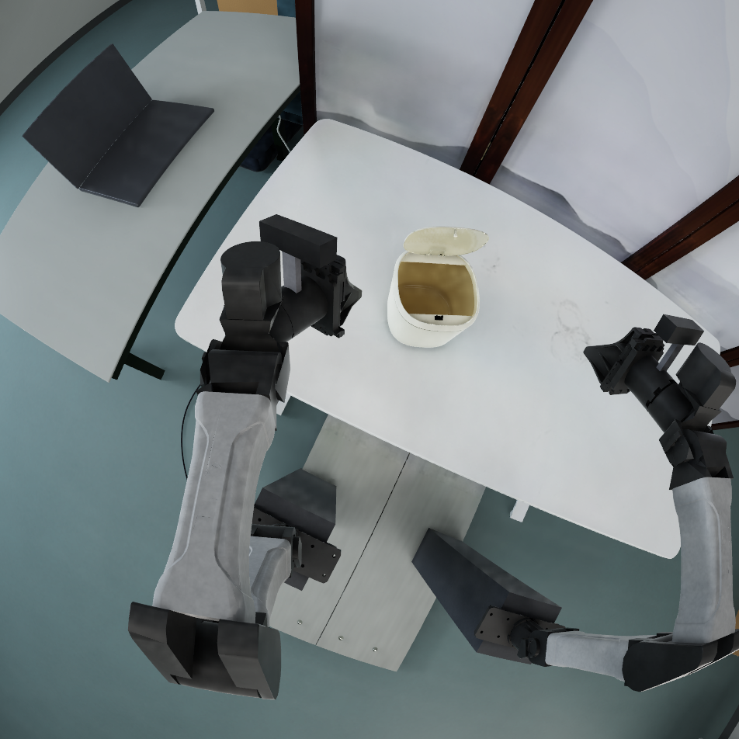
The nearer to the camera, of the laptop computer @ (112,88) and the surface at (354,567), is the laptop computer @ (112,88).
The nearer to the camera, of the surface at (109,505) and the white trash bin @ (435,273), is the white trash bin @ (435,273).
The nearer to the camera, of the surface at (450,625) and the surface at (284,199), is the surface at (284,199).
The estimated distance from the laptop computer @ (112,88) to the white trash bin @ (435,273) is 0.91 metres.
